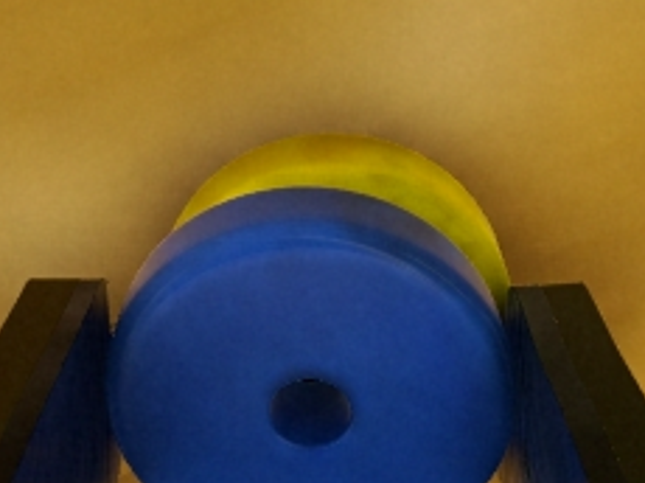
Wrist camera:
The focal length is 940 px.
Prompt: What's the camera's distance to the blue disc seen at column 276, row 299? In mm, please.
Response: Approximately 82 mm.

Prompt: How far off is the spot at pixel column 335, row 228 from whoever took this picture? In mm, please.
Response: I'd estimate 80 mm.

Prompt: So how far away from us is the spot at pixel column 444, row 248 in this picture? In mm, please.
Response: Its depth is about 85 mm.

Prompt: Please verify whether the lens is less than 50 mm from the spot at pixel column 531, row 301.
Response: No

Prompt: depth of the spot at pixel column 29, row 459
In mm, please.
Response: Approximately 68 mm.

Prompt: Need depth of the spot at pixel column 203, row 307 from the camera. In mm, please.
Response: Estimated at 83 mm.

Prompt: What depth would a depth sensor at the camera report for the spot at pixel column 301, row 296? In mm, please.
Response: Depth: 82 mm.

